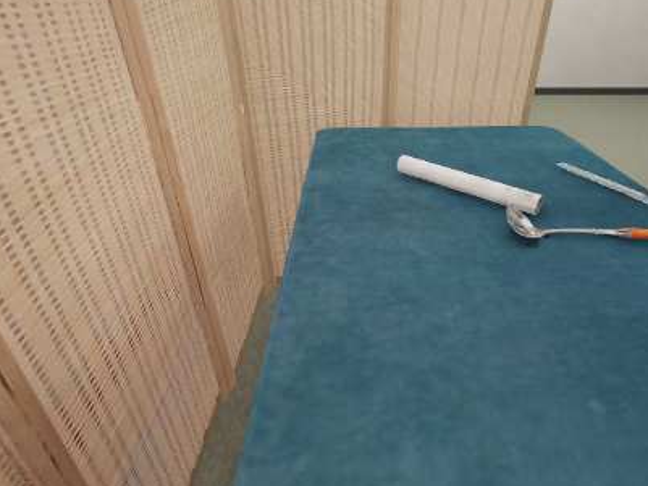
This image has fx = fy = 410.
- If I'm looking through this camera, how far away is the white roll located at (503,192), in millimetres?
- around 710 mm
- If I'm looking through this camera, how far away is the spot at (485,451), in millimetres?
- around 365 mm
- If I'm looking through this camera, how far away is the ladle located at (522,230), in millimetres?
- around 608 mm
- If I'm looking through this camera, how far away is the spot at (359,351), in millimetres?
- around 473 mm
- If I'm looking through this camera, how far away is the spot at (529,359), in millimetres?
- around 440 mm
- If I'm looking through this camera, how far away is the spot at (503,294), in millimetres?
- around 529 mm
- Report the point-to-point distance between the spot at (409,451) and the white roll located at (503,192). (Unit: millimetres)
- around 507 mm
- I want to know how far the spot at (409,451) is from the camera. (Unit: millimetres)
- around 373 mm
